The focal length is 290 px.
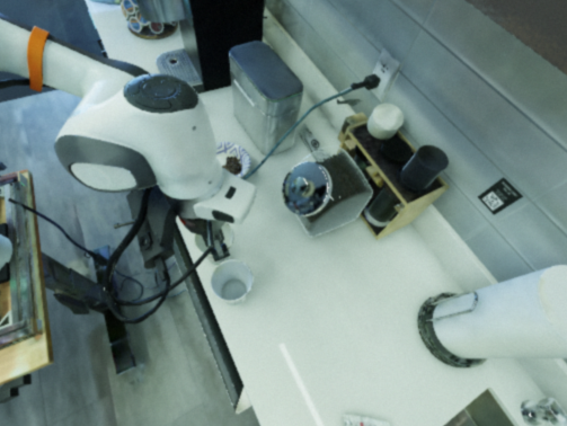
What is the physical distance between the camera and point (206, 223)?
16.72 inches

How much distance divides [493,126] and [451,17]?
0.223m

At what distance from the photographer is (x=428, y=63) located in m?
0.622

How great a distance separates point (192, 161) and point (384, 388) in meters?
0.640

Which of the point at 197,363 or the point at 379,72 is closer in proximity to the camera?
the point at 379,72

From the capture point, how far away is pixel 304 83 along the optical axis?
1066mm

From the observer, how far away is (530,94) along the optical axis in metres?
0.484

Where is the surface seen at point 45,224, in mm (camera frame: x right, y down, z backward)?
(-1343, 67, -1626)

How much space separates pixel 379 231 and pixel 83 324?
4.824 feet

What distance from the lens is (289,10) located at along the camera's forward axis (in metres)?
1.003

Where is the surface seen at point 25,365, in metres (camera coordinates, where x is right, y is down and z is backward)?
(-0.619, 0.367, -0.692)

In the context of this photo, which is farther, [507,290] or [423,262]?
[423,262]

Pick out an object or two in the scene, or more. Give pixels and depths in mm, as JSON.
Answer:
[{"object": "paper cup", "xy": [231, 289], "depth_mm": 694}, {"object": "wooden shelf organizer", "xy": [356, 125], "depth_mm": 736}, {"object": "dark cylindrical container", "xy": [421, 179], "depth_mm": 629}, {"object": "silver metal bin", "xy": [263, 87], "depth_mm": 739}]

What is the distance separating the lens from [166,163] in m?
0.323

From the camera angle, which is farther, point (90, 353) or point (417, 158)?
point (90, 353)

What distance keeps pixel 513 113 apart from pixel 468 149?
4.38 inches

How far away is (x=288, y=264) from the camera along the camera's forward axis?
0.754m

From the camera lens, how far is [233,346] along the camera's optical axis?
65.2cm
